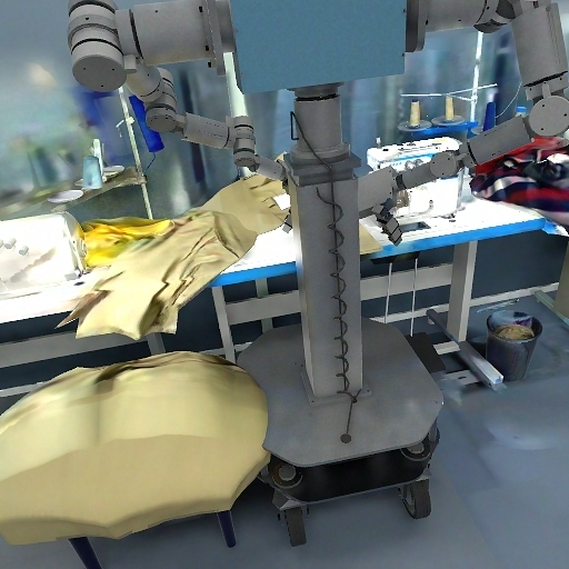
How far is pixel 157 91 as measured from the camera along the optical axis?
1058 mm

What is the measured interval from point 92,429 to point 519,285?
2126mm

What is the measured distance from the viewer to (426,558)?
4.248 feet

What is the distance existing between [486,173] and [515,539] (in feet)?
4.219

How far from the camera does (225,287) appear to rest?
2043 mm

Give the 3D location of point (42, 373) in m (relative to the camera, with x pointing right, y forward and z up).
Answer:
(-1.107, 2.084, -0.410)

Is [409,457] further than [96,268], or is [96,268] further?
[96,268]

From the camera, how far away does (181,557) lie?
1367mm

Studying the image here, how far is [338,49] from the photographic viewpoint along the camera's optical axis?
0.859 m

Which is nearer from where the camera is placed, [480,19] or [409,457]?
[480,19]

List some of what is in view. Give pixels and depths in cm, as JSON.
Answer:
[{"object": "round waste bin", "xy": [507, 350], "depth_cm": 177.7}, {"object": "thread stand", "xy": [477, 130], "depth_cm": 173.6}, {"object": "crumpled yellow material", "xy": [100, 249], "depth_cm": 151.3}]

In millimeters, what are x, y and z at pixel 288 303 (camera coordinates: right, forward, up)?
(16, 1882, -80)

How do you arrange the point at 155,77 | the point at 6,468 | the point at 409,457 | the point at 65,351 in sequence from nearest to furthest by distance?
the point at 155,77
the point at 6,468
the point at 409,457
the point at 65,351

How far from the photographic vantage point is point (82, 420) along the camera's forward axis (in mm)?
1119

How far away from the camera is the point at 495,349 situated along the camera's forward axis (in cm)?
181.9

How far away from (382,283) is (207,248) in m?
0.813

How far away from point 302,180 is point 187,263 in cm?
57.0

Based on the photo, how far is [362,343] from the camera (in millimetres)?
1506
